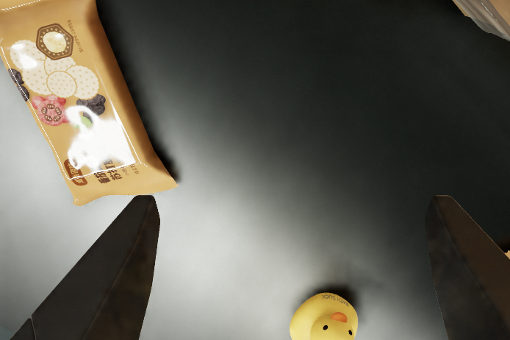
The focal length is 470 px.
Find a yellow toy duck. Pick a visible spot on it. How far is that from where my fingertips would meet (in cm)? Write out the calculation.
Where the fingertips would meet: pixel (292, 209), depth ≈ 11.2 cm
Yellow toy duck: pixel (326, 327), depth ≈ 30.0 cm
Ahead = object depth - fingertip depth = 30.0 - 11.2 = 18.8 cm
Right of the fingertips ≈ 2.6 cm
Down from the fingertips ≈ 11.1 cm
Total distance = sqrt(ahead^2 + right^2 + down^2) = sqrt(18.8^2 + 2.6^2 + 11.1^2) = 22.0 cm
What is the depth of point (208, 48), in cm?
26.5
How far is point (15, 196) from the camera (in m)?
0.301
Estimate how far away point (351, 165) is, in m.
0.294
